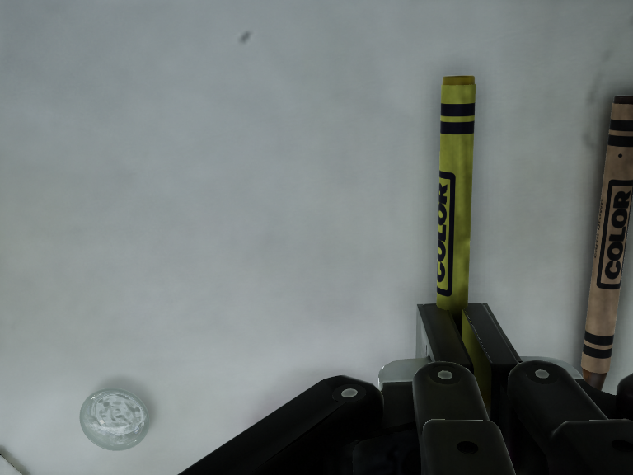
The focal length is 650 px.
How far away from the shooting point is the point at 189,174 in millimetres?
185

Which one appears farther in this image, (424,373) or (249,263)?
(249,263)

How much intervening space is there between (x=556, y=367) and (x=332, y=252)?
8.0 centimetres

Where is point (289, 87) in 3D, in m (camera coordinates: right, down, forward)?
(-0.007, -0.041, 0.178)

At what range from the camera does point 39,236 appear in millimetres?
192

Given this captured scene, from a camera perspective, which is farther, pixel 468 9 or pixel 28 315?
pixel 28 315

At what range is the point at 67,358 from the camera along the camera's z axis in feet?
0.66

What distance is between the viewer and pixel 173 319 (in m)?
0.20

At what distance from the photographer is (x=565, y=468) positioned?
9.9 centimetres

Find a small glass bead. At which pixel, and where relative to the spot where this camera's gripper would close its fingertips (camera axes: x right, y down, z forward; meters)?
(114, 420), offset (-0.096, 0.028, 0.026)

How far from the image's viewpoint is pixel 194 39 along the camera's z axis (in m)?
0.18

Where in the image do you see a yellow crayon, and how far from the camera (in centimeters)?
(450,253), 15.7 centimeters

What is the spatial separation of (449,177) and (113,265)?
0.10m

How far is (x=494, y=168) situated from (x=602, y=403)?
0.08 metres

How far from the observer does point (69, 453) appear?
21.0 cm

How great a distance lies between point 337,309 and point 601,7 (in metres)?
0.11

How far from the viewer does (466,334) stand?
6.19 inches

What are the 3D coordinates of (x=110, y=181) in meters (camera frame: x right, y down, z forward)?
(-0.059, -0.016, 0.187)

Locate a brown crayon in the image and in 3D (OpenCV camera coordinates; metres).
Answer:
(621,208), at (0.082, -0.008, 0.175)
